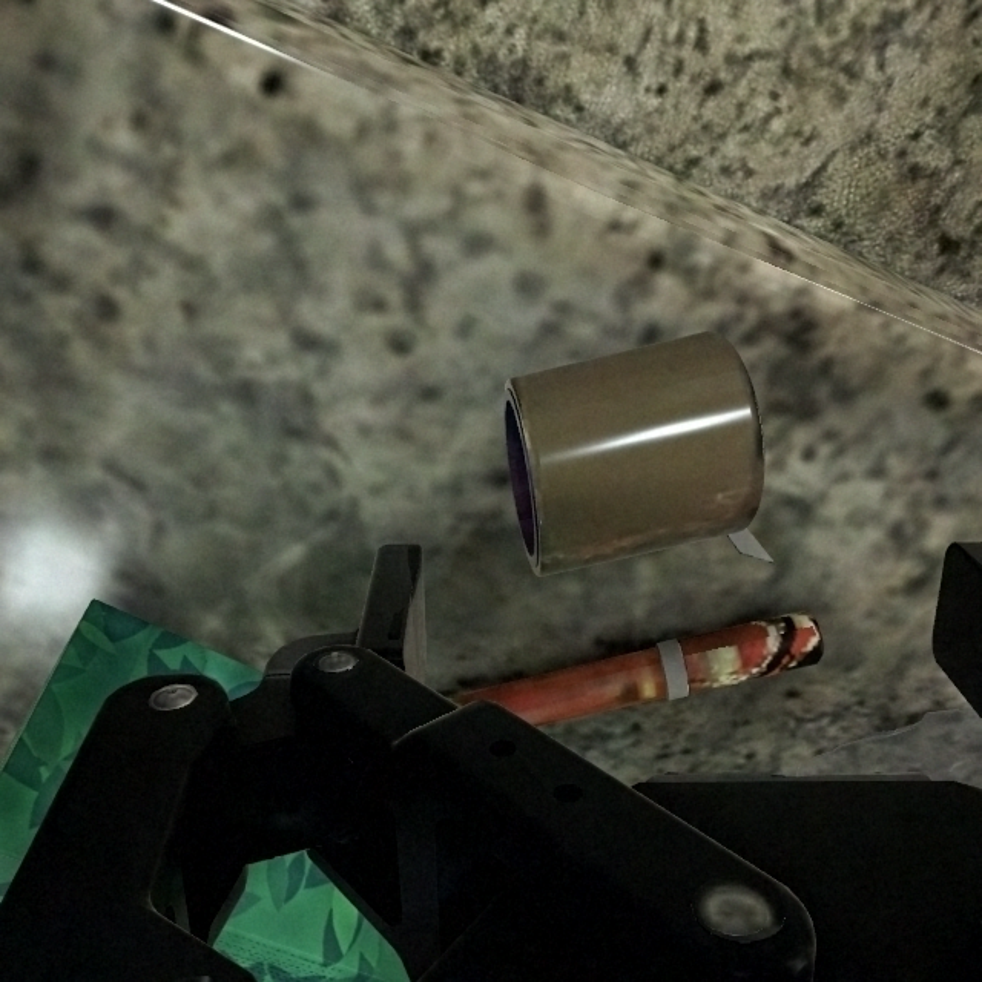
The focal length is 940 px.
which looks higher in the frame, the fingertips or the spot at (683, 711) the fingertips
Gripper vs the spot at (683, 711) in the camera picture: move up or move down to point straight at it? down
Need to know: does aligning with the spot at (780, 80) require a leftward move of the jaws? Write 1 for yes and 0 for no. 0
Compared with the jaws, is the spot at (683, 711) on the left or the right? right
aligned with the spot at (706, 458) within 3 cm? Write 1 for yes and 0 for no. 1
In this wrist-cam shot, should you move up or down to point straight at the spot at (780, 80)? up
